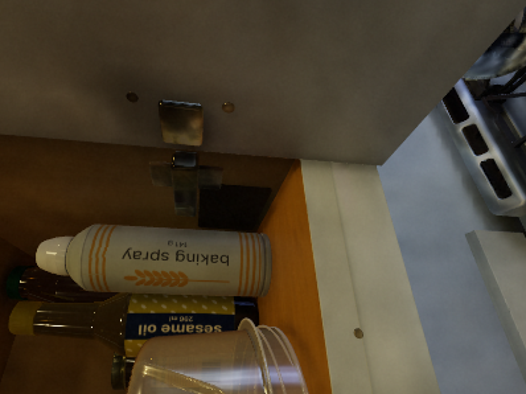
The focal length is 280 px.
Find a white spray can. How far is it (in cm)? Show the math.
Pixel: (206, 267)
Edge pixels: (35, 255), (271, 264)
Size in pixels = √((271 - 35)² + (264 - 255)²) = 236 px
Real size ≈ 18.9 cm
Distance = focal length × real size / size in pixels = 280 × 18.9 / 236 = 22.4 cm
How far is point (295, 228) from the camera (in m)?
0.177
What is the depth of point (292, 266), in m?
0.178
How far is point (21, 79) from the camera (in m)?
0.125
